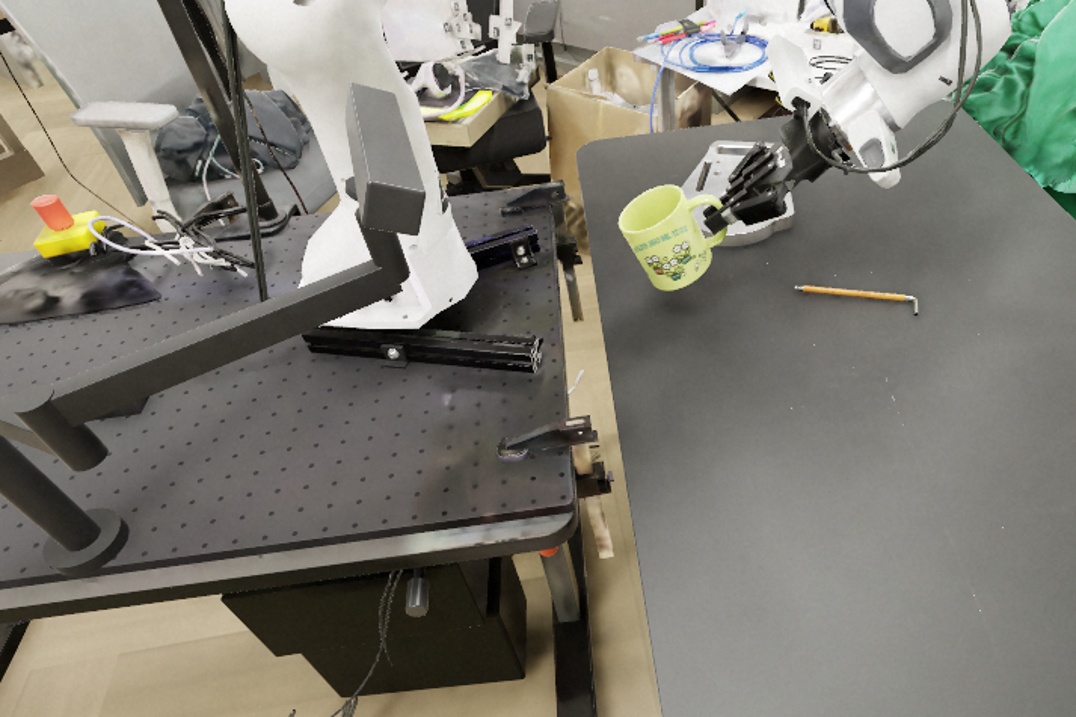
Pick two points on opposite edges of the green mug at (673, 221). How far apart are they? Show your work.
Actual size ≈ 12.2 cm
Endpoints: (653, 187), (704, 273)
Apparent size = √((704 − 653)² + (273 − 187)²) = 100 px
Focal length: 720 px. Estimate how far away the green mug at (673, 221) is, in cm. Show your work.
Depth = focal length × actual size / apparent size = 720 × 12.2 / 100 = 87.8 cm
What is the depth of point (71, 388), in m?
0.469
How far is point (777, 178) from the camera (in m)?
0.802
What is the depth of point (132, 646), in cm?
154.8
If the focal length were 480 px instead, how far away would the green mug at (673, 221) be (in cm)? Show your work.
Depth = focal length × actual size / apparent size = 480 × 12.2 / 100 = 58.6 cm
